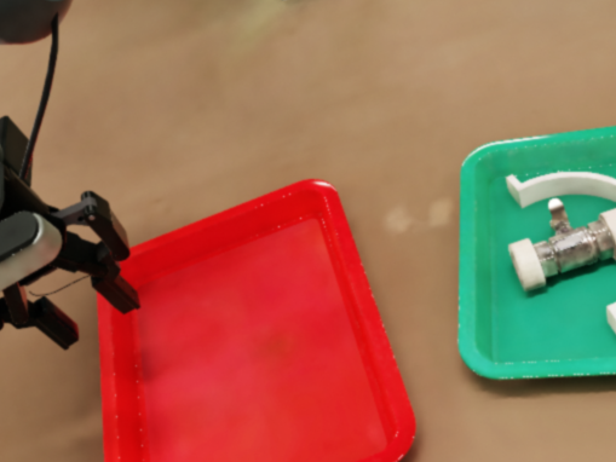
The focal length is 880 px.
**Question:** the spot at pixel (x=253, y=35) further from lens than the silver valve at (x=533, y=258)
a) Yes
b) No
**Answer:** a

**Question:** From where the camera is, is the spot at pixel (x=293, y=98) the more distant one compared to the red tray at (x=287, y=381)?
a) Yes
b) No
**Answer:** a

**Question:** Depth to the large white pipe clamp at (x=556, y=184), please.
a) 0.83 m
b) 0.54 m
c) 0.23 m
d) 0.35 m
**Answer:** a

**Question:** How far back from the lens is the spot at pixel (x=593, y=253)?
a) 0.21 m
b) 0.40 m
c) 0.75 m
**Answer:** c

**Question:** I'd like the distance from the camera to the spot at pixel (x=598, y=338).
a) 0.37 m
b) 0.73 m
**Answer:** b

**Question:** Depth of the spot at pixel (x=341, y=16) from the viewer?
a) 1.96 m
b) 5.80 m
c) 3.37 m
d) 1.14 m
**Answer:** d

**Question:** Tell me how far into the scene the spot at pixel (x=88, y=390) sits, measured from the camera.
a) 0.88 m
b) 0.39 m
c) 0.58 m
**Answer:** a

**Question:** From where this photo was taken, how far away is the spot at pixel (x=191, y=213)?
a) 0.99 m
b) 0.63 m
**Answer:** a

